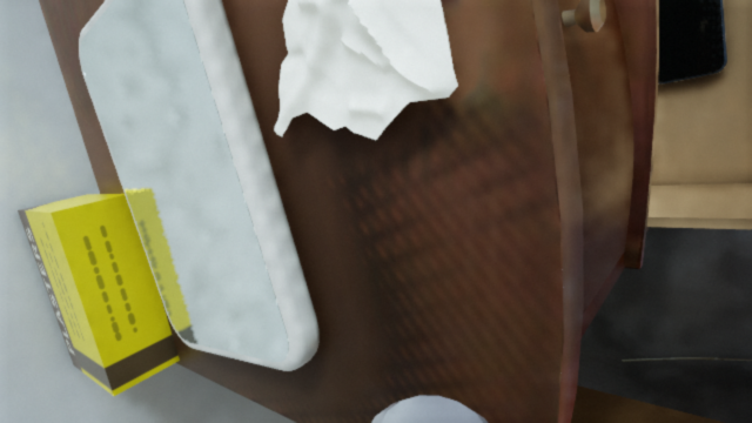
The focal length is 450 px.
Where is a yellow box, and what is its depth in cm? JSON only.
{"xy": [100, 274], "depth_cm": 33.9}
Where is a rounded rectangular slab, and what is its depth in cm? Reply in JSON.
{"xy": [220, 206], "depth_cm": 23.6}
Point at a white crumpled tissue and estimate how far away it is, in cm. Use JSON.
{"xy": [361, 64], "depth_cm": 16.5}
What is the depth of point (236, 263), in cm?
24.2
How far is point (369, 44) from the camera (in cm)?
16.0
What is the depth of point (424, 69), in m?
0.15
